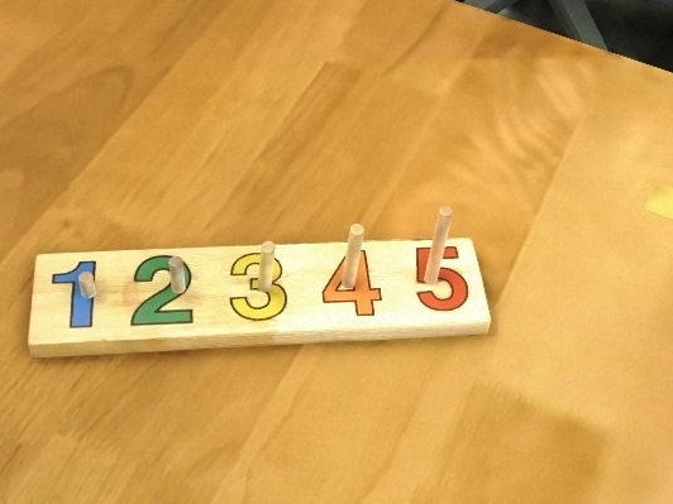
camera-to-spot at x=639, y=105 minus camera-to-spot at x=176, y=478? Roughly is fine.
0.18 meters

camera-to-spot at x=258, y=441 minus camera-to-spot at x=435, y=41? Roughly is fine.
-0.19 meters

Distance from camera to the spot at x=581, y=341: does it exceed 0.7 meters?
no

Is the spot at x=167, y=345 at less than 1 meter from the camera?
yes

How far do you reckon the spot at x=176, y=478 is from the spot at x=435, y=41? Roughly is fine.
0.33 meters

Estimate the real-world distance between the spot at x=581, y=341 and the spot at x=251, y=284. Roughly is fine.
0.16 meters

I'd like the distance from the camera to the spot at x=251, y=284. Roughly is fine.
0.55 meters

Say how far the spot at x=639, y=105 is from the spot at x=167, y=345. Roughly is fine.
0.32 meters

